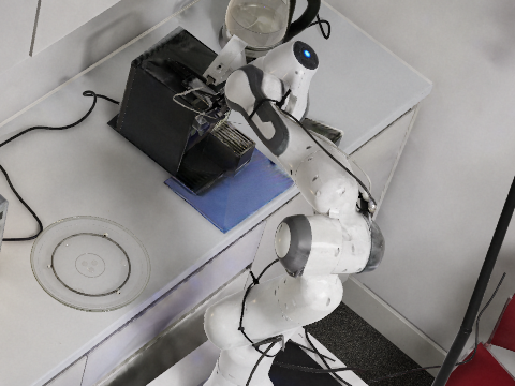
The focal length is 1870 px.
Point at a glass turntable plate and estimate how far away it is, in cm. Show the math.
Position in the image: (102, 305)
Endpoints: (31, 263), (150, 263)
Span in the image = 150 - 31 = 119 px
Physical span ≈ 26.6 cm
Distance = focal length · physical span / span in the image = 1870 · 26.6 / 119 = 418.0 cm
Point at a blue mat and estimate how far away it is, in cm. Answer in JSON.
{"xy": [230, 207], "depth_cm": 431.7}
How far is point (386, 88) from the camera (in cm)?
466.3
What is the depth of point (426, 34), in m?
4.629
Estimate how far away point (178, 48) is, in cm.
428.2
